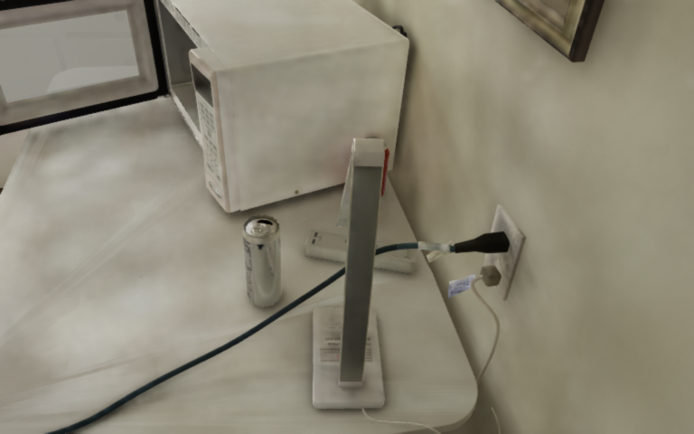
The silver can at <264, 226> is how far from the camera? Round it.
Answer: 0.85 metres
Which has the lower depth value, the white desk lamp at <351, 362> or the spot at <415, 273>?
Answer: the white desk lamp at <351, 362>
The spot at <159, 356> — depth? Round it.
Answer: 0.84 metres
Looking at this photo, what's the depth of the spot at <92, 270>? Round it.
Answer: 0.97 metres
